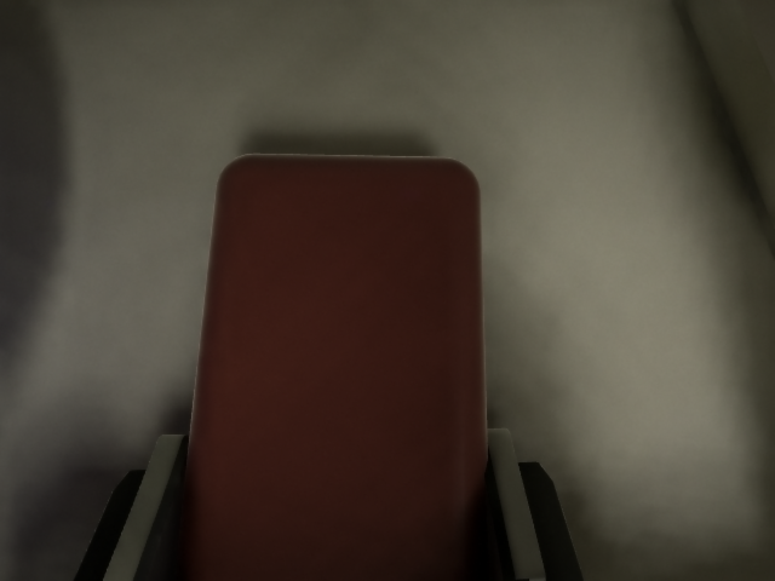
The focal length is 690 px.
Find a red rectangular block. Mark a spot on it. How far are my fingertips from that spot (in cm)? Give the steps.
Where the fingertips would meet: at (341, 446), depth ~ 14.0 cm
Red rectangular block: at (360, 425), depth ~ 12.0 cm
Ahead = object depth - fingertip depth = 12.0 - 14.0 = -2.0 cm
Right of the fingertips ~ 0.5 cm
Down from the fingertips ~ -0.8 cm
Total distance = sqrt(ahead**2 + right**2 + down**2) = sqrt((-2.0)**2 + 0.5**2 + (-0.8)**2) = 2.2 cm
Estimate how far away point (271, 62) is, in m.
0.199
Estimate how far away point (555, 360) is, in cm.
17.4
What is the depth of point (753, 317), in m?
0.179
